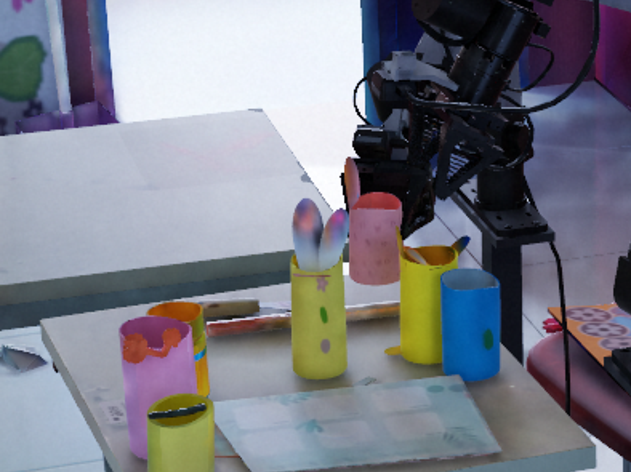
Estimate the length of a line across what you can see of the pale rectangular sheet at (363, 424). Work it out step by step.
Actual size: about 28.4 cm
Opposite edges: (226, 437), (481, 413)
Apparent size = sqrt((481 - 226)^2 + (437 - 413)^2) = 256 px
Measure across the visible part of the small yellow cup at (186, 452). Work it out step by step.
Actual size: about 6.9 cm
Opposite edges: (147, 452), (214, 452)
Apparent size = 214 - 147 = 67 px
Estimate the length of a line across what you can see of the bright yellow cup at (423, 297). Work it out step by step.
Actual size: about 13.9 cm
Opposite edges: (415, 362), (431, 245)
Apparent size = sqrt((431 - 415)^2 + (362 - 245)^2) = 118 px
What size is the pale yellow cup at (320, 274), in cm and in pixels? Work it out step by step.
Actual size: about 19.2 cm
Opposite edges: (320, 214), (320, 378)
Apparent size = 378 - 214 = 164 px
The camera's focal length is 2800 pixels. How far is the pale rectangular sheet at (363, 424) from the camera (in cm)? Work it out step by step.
Depth = focal length * actual size / apparent size = 2800 * 28.4 / 256 = 310.6 cm
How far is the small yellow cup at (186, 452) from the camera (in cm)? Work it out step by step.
Depth = focal length * actual size / apparent size = 2800 * 6.9 / 67 = 288.4 cm
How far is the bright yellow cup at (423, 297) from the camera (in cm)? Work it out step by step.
Depth = focal length * actual size / apparent size = 2800 * 13.9 / 118 = 329.8 cm
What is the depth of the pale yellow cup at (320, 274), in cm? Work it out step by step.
Depth = focal length * actual size / apparent size = 2800 * 19.2 / 164 = 327.8 cm
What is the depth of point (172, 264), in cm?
357.7
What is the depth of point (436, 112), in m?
2.870
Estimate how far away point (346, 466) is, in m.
2.991
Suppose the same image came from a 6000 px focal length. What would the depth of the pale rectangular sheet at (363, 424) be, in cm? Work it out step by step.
Depth = focal length * actual size / apparent size = 6000 * 28.4 / 256 = 665.6 cm
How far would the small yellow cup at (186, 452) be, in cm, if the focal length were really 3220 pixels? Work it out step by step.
Depth = focal length * actual size / apparent size = 3220 * 6.9 / 67 = 331.6 cm
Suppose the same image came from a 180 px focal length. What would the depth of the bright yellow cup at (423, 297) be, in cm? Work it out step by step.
Depth = focal length * actual size / apparent size = 180 * 13.9 / 118 = 21.2 cm
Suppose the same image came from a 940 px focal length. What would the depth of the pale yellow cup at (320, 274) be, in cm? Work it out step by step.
Depth = focal length * actual size / apparent size = 940 * 19.2 / 164 = 110.0 cm
